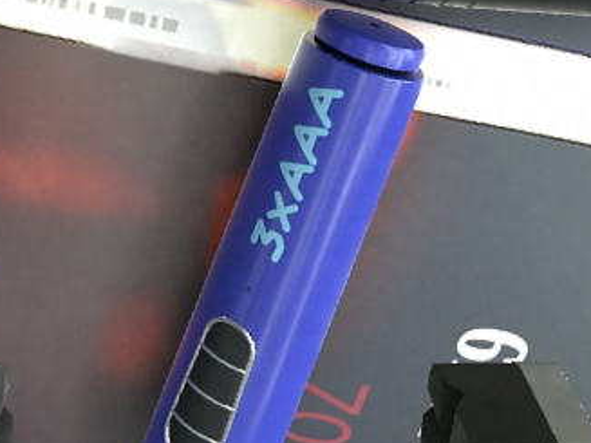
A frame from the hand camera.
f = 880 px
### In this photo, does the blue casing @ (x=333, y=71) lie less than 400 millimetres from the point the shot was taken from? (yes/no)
Yes.

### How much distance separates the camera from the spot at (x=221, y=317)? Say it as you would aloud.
Two hundred thirty-six millimetres.

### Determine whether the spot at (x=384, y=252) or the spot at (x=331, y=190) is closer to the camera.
The spot at (x=331, y=190).

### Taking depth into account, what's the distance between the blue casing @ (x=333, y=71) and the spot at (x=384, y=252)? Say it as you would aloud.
Eighty millimetres.

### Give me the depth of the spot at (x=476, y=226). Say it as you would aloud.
Two hundred sixty-nine millimetres.

